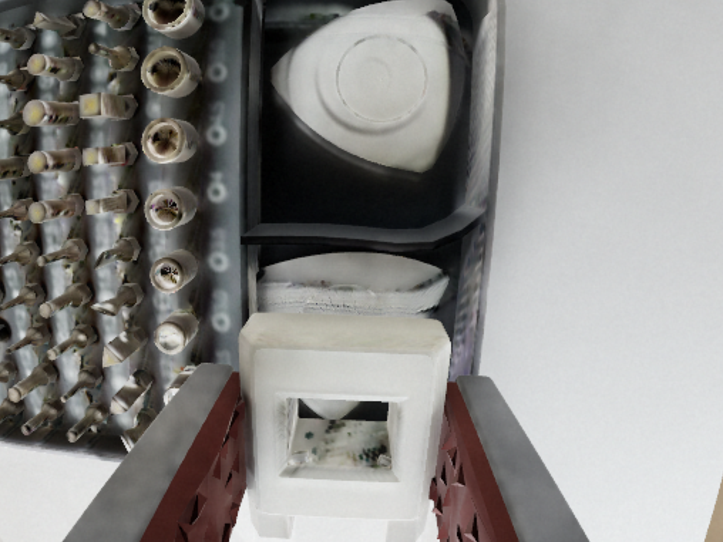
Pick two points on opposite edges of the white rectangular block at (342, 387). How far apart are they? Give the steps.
Real size ≈ 2.8 cm
Endpoints: (337, 517), (346, 314)
Size in the image = √((346 - 337)² + (517 - 314)²) = 203 px
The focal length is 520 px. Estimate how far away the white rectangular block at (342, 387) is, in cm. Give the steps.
Depth = focal length · real size / size in the image = 520 · 2.8 / 203 = 7.2 cm
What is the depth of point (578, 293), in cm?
13.0
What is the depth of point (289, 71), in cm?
8.2
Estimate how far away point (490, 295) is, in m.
0.131
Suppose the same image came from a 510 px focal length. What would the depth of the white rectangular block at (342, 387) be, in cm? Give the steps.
Depth = focal length · real size / size in the image = 510 · 2.8 / 203 = 7.0 cm
